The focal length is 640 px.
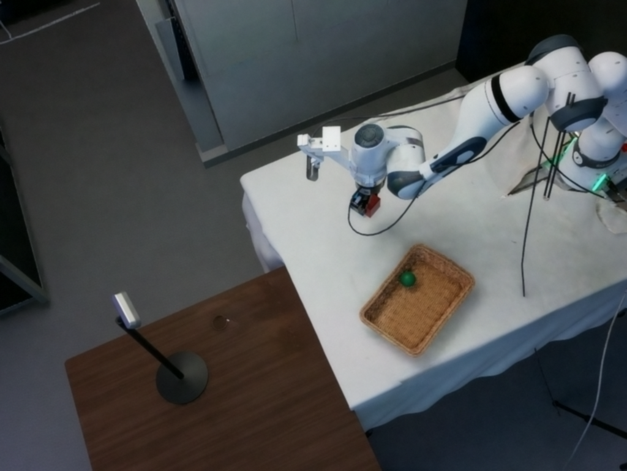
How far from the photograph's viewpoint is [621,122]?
156.7 cm

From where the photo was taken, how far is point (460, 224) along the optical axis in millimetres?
1925

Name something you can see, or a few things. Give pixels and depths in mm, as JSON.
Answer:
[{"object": "brown wicker basket", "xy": [389, 317], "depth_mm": 1806}]

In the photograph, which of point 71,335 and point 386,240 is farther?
point 71,335

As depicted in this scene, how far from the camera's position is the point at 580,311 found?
1.916 metres

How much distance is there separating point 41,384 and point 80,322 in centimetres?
28.3

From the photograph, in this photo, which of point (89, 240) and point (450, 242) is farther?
point (89, 240)

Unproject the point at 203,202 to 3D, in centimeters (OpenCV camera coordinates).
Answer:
(-49.7, -14.8, 289.0)

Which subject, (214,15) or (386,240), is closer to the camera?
(386,240)

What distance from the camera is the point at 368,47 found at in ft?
8.949

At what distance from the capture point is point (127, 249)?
281.3 centimetres

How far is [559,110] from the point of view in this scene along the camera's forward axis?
1.367m

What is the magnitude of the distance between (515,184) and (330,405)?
869 mm

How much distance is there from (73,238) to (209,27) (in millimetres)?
1185

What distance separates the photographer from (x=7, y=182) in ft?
9.175

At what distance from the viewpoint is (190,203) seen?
2892 millimetres

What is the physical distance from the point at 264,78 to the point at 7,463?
181.1 centimetres

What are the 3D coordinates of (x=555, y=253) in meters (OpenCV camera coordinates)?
(0.706, 0.053, 1.862)
